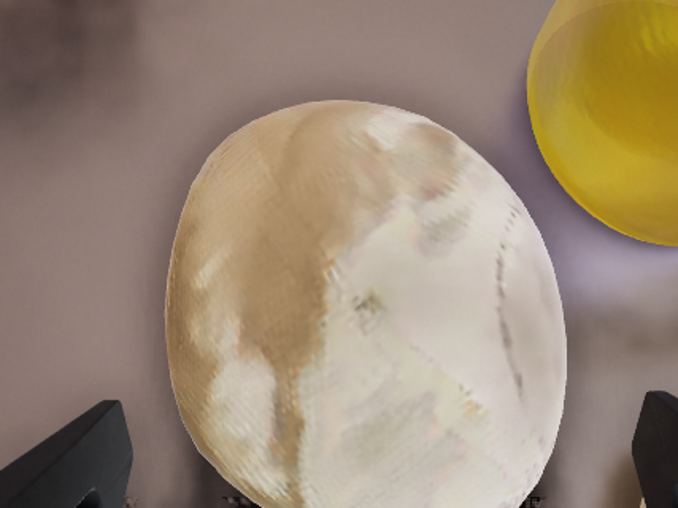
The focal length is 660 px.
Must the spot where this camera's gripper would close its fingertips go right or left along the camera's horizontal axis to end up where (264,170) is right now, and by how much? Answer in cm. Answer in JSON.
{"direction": "left", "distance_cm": 2.1}

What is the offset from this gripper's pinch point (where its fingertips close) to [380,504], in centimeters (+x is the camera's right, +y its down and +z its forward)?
(0.1, 1.7, 0.7)

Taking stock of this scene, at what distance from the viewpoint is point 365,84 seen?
168 mm

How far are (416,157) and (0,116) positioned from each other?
0.111 metres

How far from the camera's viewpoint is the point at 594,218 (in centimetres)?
15.9

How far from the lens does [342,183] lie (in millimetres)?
121

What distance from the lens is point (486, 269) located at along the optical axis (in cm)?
11.8

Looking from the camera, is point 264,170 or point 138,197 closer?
point 264,170

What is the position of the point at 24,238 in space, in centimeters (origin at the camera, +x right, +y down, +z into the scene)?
(-7.6, -0.4, 16.0)

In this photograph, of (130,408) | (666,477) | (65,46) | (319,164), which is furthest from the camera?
(65,46)

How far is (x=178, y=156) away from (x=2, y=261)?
4.9cm

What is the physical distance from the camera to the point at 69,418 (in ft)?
0.493

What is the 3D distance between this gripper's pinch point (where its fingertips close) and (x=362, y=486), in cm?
1.5

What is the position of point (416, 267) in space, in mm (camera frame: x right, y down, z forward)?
(14, 2, 115)

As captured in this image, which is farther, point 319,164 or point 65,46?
point 65,46

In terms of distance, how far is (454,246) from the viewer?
0.117 m

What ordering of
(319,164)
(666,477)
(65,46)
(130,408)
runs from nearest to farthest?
(666,477), (319,164), (130,408), (65,46)

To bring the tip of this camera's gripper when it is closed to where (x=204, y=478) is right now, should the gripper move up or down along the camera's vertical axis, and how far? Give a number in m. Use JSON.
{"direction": "down", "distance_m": 0.021}

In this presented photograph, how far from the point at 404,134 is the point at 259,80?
5.7cm

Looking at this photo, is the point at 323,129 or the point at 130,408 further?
the point at 130,408

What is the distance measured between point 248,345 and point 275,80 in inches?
3.02

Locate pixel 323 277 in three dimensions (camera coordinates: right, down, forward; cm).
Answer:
(-0.3, 0.4, 11.7)

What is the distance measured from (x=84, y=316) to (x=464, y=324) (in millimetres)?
92

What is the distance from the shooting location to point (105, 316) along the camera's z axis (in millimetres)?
156

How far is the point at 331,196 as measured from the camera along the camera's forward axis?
0.121m

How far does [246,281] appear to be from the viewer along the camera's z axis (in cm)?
12.4
